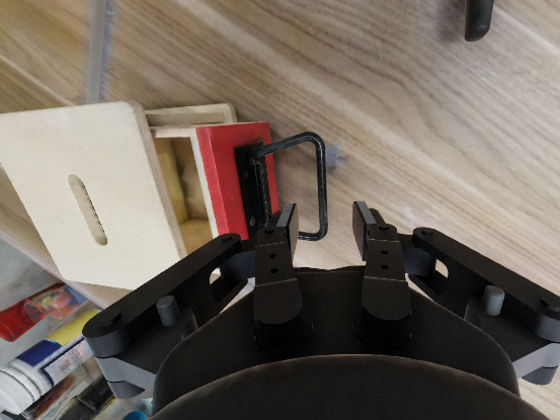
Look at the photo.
How far away from the viewer does the black spring clamp at (481,15) sit, in inches?
=> around 5.1 inches
Depth check: which is nearer the camera, the clear cup at (55,302) or the light wooden box at (104,169)?
=> the light wooden box
Depth reading at the red cup at (11,325), in inches?
=> around 27.3 inches
What is the distance between the camera and the white cylindrical container at (49,358), in inches?
=> around 26.4 inches
If you measured from the camera, would pixel (377,30) or pixel (362,334) be closer?
=> pixel (362,334)
How far into the scene is pixel (348,183), counting from the camera, in inches?
=> around 9.4 inches
From the camera, how far is pixel (346,92), in inches?
=> around 8.2 inches
